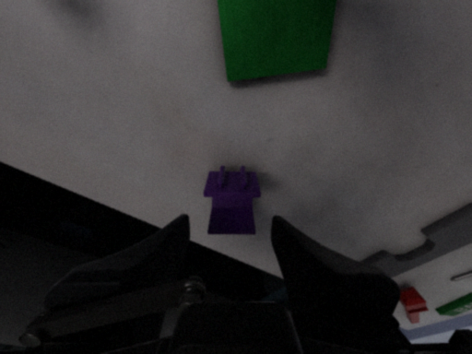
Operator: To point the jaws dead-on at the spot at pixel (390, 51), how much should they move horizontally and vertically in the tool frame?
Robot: right: 107 millimeters; up: 122 millimeters
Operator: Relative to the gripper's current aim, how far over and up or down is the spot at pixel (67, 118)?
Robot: left: 129 millimeters; up: 81 millimeters
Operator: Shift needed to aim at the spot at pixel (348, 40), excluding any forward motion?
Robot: right: 76 millimeters; up: 127 millimeters
